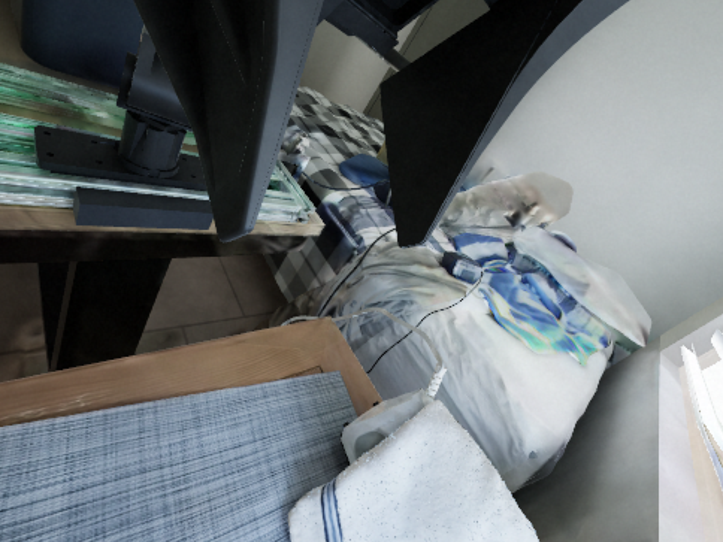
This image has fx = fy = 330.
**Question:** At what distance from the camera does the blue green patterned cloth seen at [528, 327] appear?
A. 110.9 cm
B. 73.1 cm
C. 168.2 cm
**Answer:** A. 110.9 cm

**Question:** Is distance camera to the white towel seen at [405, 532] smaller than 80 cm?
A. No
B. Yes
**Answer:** B. Yes

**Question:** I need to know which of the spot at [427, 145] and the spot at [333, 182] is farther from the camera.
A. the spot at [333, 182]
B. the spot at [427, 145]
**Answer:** A. the spot at [333, 182]

